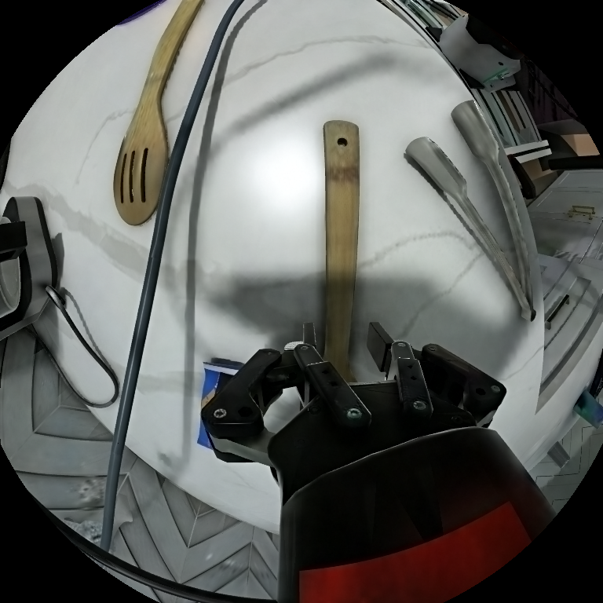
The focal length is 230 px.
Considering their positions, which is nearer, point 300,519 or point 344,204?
point 300,519

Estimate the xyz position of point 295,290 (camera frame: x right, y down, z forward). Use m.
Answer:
(-0.004, -0.008, 0.171)

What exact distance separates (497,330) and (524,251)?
0.295 feet

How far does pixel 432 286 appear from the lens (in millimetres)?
171

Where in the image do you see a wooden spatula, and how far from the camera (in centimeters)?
(341, 264), 15.6 centimeters

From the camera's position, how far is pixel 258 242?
16.0 cm

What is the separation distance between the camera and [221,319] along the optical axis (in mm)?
177

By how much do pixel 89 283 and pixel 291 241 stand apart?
0.703 feet

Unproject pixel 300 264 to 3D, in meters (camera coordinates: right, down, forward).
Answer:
(-0.001, -0.026, 0.165)

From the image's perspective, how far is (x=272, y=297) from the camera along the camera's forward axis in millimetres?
172

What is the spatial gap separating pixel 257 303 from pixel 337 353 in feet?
0.24

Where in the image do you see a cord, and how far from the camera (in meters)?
[195, 99], 0.097 meters

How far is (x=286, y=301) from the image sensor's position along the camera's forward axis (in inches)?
6.81

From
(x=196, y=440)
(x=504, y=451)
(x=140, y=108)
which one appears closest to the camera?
(x=504, y=451)

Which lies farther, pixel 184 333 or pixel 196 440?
pixel 196 440

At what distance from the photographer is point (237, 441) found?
0.07 m

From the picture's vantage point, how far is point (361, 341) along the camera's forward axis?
0.18 meters

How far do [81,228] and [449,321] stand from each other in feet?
1.22

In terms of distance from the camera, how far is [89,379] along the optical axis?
0.667 ft
